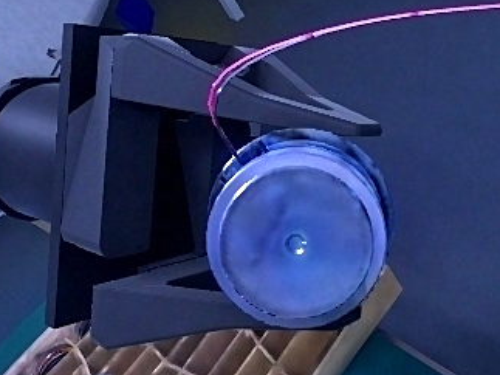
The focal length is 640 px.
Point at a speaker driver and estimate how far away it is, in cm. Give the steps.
Location: (313, 228)
Edge pixels: (300, 127), (300, 328)
Apparent span = 328 - 127 = 201 px
Actual span: about 5.3 cm
Depth = focal length * actual span / apparent span = 640 * 5.3 / 201 = 16.9 cm
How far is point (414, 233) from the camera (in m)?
1.597
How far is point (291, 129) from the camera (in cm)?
17.7
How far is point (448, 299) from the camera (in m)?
1.431
